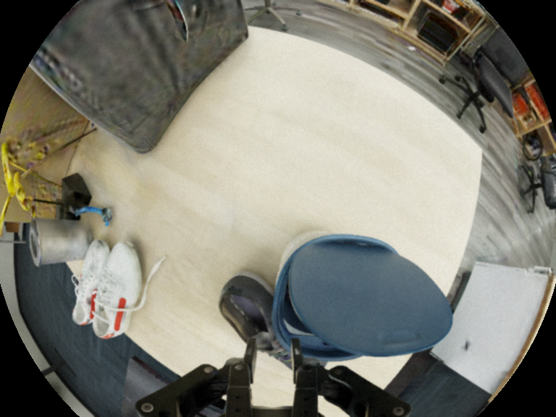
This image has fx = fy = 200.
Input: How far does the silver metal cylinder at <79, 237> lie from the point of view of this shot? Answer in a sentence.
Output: The silver metal cylinder at <79, 237> is at a depth of 28 centimetres.
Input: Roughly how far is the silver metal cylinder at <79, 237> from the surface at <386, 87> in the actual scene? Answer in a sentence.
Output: The distance separating the silver metal cylinder at <79, 237> and the surface at <386, 87> is roughly 74 centimetres.
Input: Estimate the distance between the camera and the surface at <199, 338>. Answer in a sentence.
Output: In camera coordinates, the surface at <199, 338> has a depth of 30 centimetres.
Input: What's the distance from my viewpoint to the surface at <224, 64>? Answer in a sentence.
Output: The z-distance from the camera to the surface at <224, 64> is 34 centimetres.
